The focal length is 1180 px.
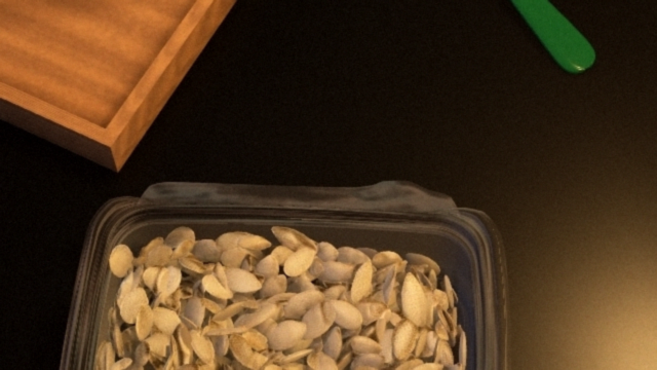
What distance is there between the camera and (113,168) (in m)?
0.61

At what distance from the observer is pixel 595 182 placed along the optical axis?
608 millimetres

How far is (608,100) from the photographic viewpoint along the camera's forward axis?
0.63 m

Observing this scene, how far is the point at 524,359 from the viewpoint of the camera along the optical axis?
55.9 cm

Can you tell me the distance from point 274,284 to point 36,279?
0.13m

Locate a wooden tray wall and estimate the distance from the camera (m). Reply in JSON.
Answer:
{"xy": [49, 127], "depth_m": 0.603}

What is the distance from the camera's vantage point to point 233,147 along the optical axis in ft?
2.02

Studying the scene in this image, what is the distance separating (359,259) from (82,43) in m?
0.21

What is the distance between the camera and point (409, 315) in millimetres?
518

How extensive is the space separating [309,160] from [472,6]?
13.7 centimetres

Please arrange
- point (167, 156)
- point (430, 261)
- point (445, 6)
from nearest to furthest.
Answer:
point (430, 261)
point (167, 156)
point (445, 6)

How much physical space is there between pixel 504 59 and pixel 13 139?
26.7cm

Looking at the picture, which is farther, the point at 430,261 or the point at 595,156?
the point at 595,156

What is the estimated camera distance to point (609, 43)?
0.65 m

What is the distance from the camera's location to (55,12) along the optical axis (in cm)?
65.0

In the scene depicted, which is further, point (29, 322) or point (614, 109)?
point (614, 109)

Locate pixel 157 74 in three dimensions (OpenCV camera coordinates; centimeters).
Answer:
(-8.8, -5.7, 60.9)

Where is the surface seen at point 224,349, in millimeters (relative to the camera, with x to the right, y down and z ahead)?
(-45, 70, 504)
